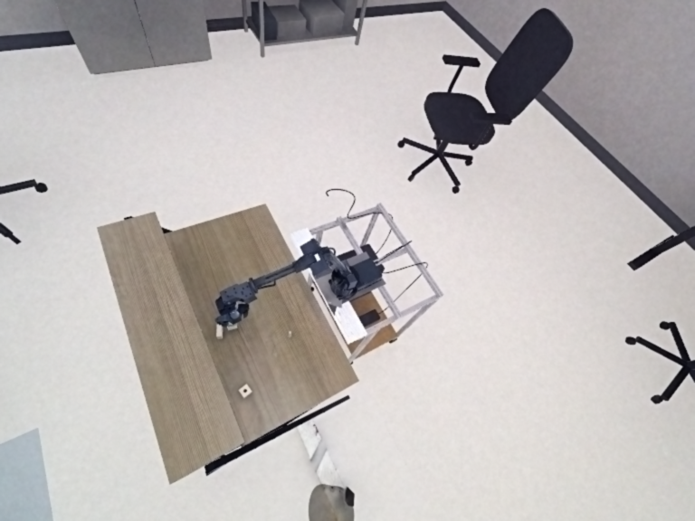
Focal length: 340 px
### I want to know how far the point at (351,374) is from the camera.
The distance between the lens and the point at (351,374) is 1.15 metres.

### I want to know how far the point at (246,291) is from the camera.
The distance between the lens and the point at (246,291) is 0.90 metres.

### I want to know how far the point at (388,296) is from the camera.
The distance between the lens and the point at (388,296) is 1.32 metres.

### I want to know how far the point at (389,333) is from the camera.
The distance between the lens and the point at (389,333) is 1.83 metres.

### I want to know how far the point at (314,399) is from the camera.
The distance between the lens and the point at (314,399) is 1.09 metres.

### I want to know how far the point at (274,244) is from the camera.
The distance between the lens and the point at (274,244) is 1.34 metres.

